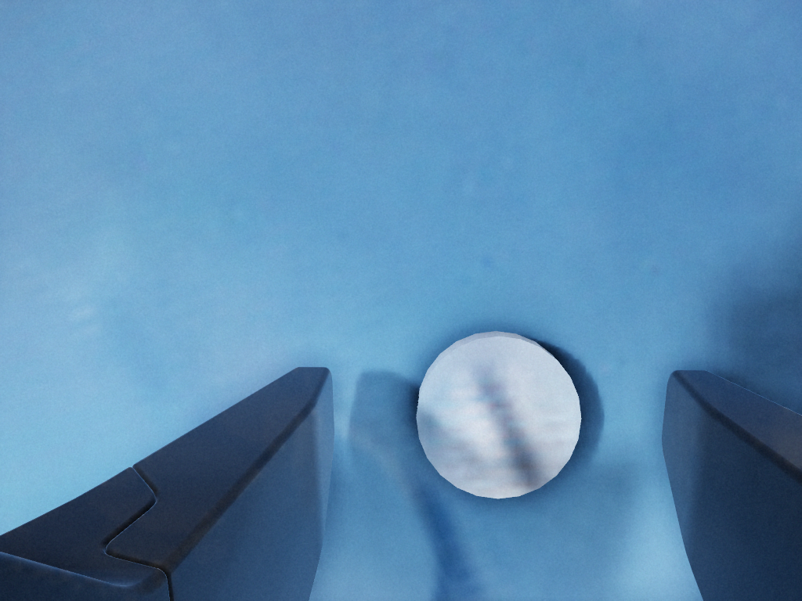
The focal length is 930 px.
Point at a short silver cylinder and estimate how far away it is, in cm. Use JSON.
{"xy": [521, 437], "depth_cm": 11.4}
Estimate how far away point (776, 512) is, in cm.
7.9
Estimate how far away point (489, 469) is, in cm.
11.4
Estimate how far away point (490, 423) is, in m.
0.114
